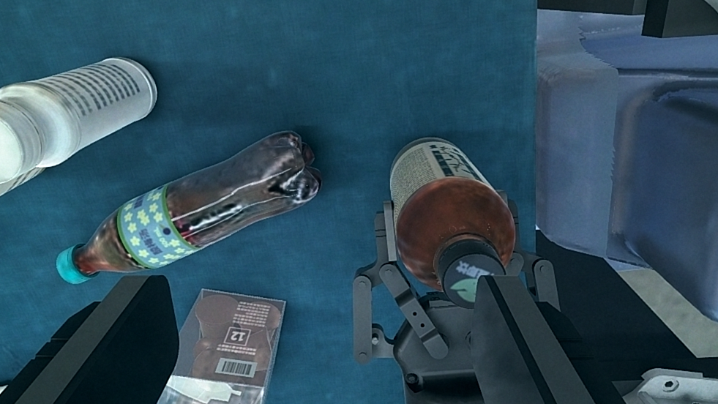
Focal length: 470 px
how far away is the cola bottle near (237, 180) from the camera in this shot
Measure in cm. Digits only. 35
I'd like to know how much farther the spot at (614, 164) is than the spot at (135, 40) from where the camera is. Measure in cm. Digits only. 21
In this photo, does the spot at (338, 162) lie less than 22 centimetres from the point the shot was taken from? no
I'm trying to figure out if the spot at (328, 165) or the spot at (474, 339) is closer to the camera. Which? spot at (474, 339)
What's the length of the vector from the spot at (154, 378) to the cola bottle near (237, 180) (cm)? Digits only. 28
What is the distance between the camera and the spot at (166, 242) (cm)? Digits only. 37
